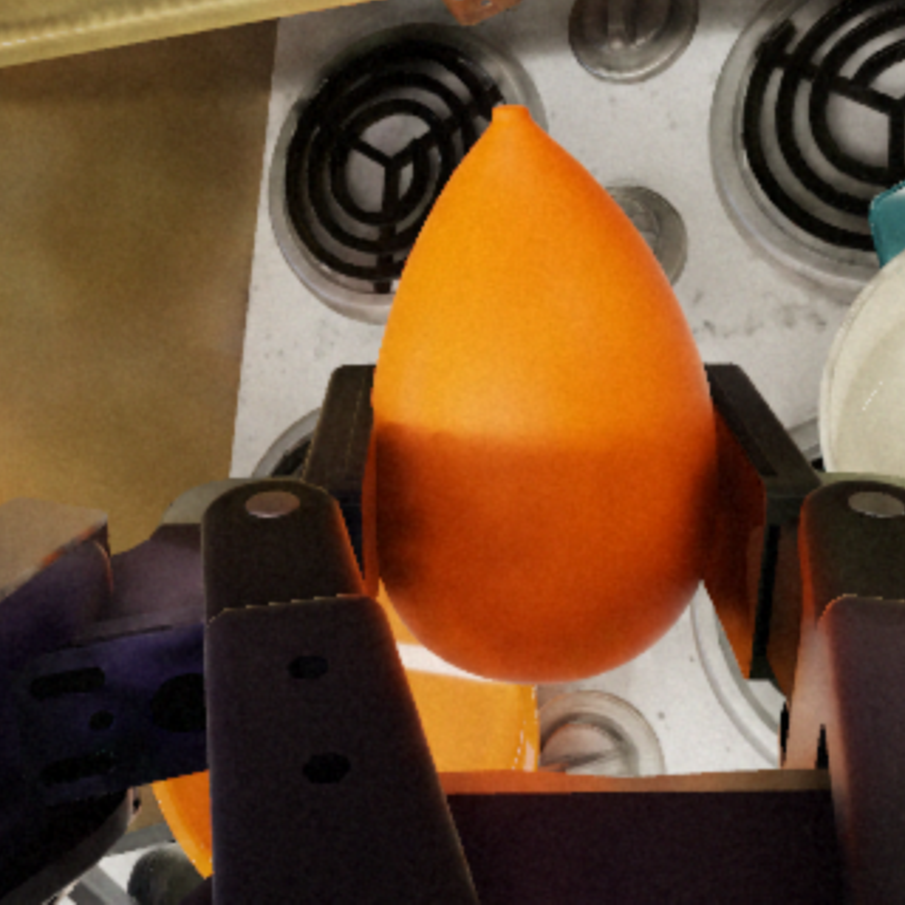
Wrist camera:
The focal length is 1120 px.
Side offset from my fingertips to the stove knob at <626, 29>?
right 5.5 centimeters
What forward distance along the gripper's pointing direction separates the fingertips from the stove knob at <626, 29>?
approx. 31.1 centimeters
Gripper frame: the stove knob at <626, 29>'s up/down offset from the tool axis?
up 3.4 centimeters
